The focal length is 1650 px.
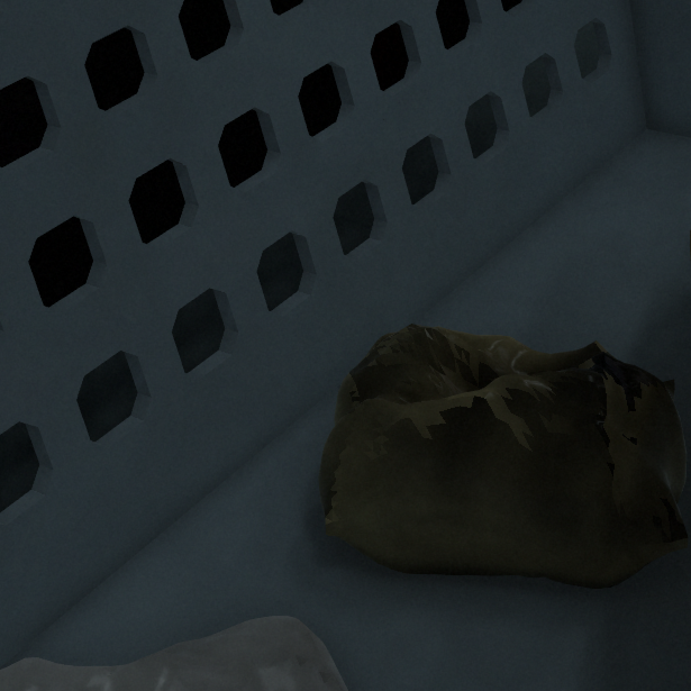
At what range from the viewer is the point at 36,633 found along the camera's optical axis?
166mm

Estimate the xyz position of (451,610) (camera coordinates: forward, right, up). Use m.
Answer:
(0.165, 0.010, -0.026)

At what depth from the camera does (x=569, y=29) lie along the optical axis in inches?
9.58

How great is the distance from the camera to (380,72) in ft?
5.946

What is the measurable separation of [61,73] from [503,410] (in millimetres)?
58

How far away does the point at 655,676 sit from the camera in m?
0.156

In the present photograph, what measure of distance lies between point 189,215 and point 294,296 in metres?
0.019

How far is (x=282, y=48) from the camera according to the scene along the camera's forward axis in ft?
0.649

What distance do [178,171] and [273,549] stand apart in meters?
0.044

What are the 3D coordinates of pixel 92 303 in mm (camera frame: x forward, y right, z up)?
(174, -27, 4)

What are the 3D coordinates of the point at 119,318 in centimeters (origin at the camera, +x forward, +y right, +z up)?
(17.6, -2.4, 0.3)

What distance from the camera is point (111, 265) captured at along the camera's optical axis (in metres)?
0.176

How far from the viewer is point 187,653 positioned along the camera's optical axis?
0.140m

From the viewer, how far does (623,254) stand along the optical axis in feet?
0.735

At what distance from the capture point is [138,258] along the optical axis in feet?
0.586
